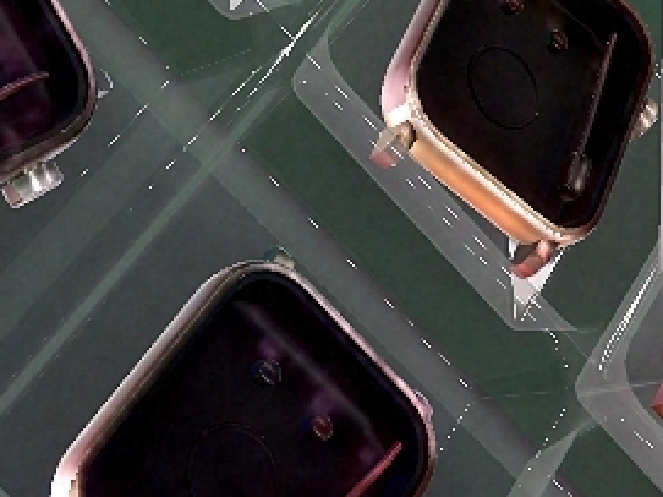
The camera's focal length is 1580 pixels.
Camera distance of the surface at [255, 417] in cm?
About 19cm.
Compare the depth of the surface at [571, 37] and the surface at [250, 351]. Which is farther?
The surface at [571, 37].
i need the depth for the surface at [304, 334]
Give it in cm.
About 20cm.
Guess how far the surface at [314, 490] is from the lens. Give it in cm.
About 19cm.
